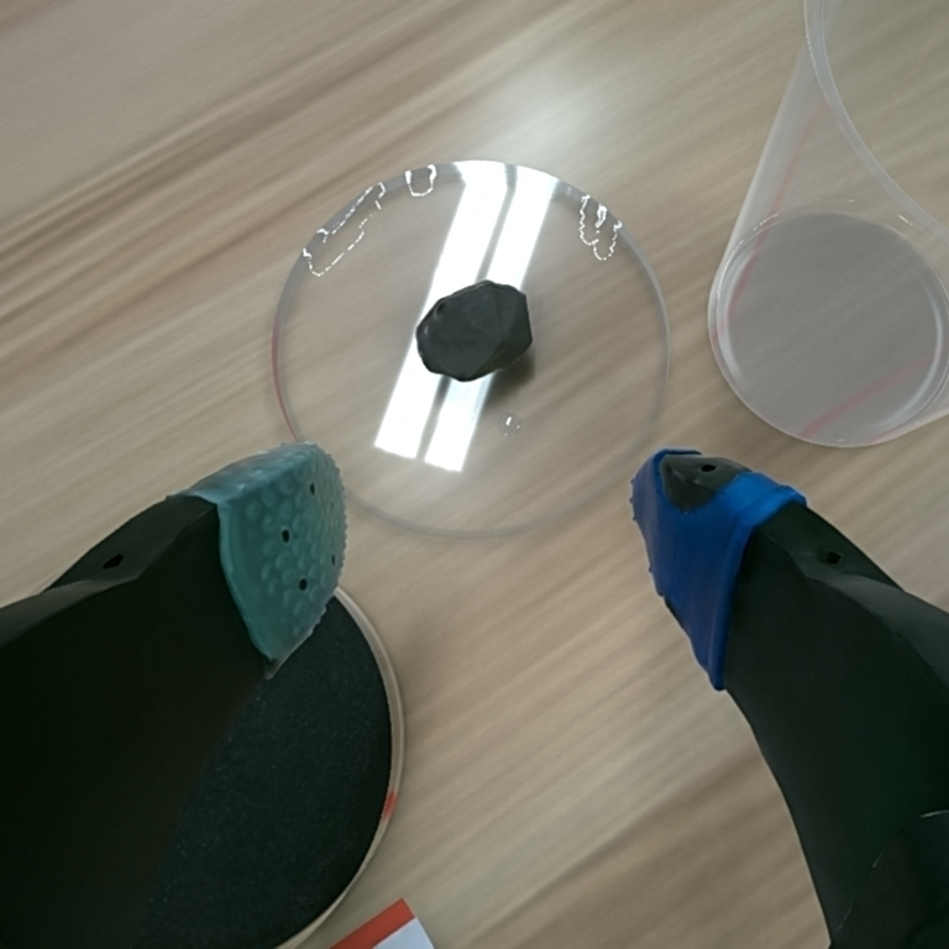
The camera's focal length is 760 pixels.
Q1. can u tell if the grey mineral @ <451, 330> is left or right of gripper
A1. It's left for the grey mineral @ <451, 330>.

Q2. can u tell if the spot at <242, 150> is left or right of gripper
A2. It's left for the spot at <242, 150>.

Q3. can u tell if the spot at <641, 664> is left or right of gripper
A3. It's right for the spot at <641, 664>.

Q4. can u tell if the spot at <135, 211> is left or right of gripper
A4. It's left for the spot at <135, 211>.

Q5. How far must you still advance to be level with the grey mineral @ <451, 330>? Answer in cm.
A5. I'd say 5.6 cm.

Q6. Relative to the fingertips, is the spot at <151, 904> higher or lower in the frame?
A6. The spot at <151, 904> is lower in the frame.

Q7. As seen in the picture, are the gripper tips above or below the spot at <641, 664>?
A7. In the picture, the gripper tips are above the spot at <641, 664>.

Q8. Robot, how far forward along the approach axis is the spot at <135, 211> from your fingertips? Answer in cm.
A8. 9.5 cm or so.

